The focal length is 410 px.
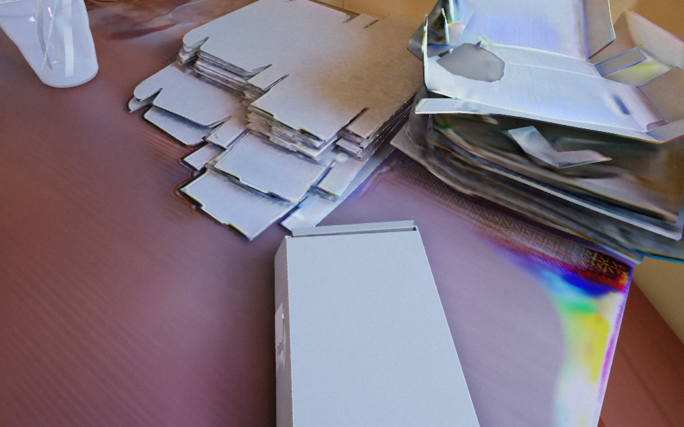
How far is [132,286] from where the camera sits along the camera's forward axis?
25.2 cm

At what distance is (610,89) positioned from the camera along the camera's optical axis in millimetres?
324

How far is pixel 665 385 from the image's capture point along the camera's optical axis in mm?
925

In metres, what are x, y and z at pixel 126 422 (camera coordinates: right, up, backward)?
(-0.106, -0.103, -0.202)

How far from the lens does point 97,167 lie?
1.054 feet

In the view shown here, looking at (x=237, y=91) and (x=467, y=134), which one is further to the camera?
(x=237, y=91)

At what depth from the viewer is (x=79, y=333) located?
0.757 feet

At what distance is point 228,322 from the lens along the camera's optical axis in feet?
0.783

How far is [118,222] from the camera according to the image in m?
0.285

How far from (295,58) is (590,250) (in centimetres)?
29.4

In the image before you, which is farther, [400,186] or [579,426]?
[400,186]

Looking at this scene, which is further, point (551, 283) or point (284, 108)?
point (284, 108)

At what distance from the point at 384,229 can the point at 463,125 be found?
98mm

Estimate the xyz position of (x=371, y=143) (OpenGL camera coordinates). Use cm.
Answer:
(2.3, 5.6, -32.6)

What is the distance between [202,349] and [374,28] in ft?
1.190

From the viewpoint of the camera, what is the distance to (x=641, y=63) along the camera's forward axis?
351 mm

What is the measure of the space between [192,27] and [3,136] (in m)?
0.237
